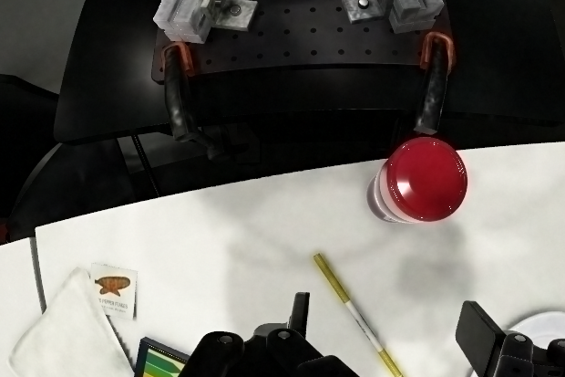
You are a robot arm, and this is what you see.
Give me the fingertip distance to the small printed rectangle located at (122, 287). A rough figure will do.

28 cm

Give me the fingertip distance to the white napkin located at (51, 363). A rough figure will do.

41 cm

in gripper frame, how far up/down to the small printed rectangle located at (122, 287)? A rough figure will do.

down 5 cm

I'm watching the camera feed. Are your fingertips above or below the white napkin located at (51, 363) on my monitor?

above

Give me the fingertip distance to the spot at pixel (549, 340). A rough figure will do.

27 cm

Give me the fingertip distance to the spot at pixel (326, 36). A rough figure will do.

26 cm

